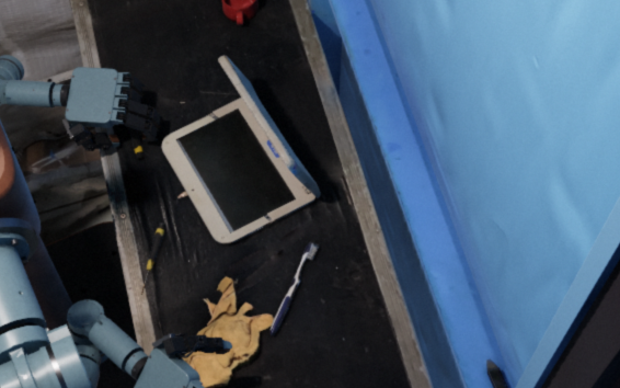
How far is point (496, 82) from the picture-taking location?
1484 mm

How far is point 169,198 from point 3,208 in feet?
1.913

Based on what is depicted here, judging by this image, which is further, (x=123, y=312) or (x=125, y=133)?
(x=123, y=312)

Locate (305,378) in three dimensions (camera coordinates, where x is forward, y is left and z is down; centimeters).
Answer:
(205.6, 0.9, 32.0)

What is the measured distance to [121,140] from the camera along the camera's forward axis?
225.9cm

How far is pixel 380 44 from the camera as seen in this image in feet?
6.732

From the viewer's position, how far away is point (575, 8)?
1.175 m

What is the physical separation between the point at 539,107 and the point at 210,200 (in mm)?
952

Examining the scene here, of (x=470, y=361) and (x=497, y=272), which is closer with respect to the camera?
(x=497, y=272)

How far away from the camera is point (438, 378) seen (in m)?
2.430

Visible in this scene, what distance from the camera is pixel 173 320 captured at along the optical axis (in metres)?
2.100

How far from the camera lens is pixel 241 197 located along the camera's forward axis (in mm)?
2194

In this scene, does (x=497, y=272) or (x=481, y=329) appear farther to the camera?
(x=481, y=329)

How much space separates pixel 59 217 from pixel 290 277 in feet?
3.412

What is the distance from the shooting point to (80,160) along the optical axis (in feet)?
9.966

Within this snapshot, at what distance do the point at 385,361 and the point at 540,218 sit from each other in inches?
27.04

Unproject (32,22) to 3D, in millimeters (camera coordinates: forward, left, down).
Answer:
(2590, 623, -385)
